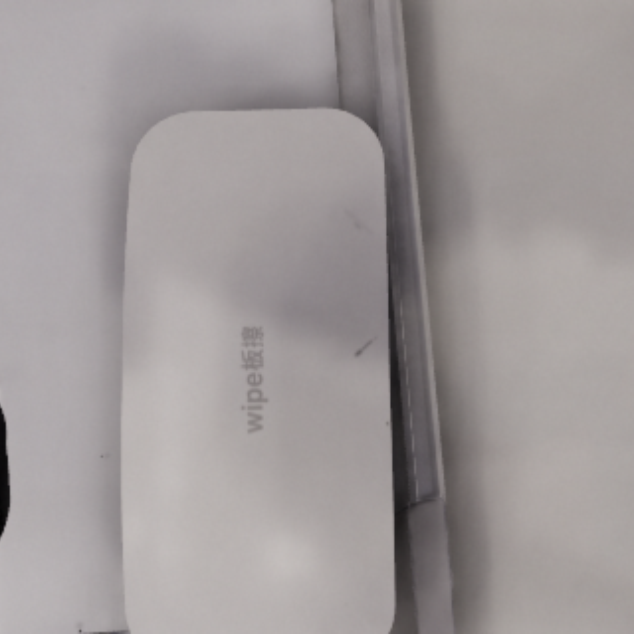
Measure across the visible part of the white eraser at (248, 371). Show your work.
Actual size ~ 5.9 cm
Edges: (123, 371), (390, 371)
Apparent size = 390 - 123 = 267 px
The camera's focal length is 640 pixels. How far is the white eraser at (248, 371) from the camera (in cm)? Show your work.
Distance from the camera = focal length * actual size / apparent size = 640 * 5.9 / 267 = 14.1 cm
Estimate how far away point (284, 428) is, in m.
0.14
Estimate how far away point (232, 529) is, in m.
0.14
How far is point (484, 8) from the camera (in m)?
0.19
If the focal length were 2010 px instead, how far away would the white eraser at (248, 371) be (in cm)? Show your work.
Distance from the camera = focal length * actual size / apparent size = 2010 * 5.9 / 267 = 44.4 cm
